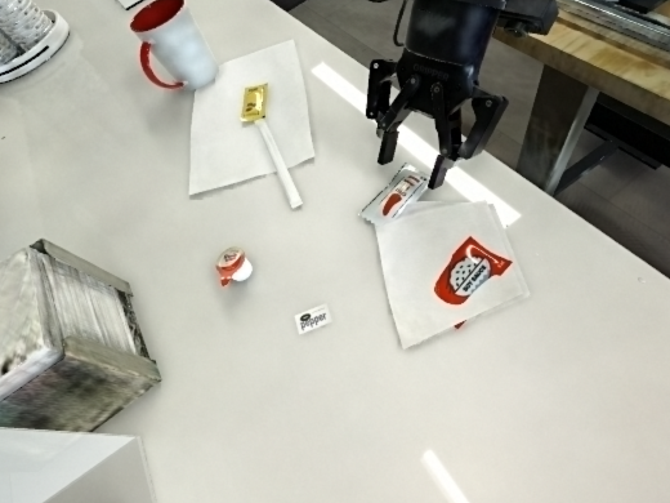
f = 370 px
> Which has more distance from the camera: the white paper napkin at (428, 235) or the round white tray at (38, 58)?
The round white tray, I'd say.
> For this photo, is the napkin holder at (97, 370) or the point at (624, 437) closer to the camera?
Looks like the point at (624, 437).
> I want to know how far the round white tray at (38, 58) is from the napkin holder at (97, 370). Answer in centimetres.
Just about 82.1 cm.
